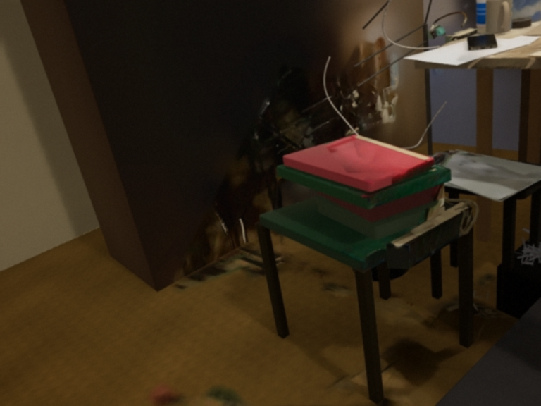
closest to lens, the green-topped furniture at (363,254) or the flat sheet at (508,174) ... green-topped furniture
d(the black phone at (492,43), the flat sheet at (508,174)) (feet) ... 1.2
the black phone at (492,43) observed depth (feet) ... 4.5
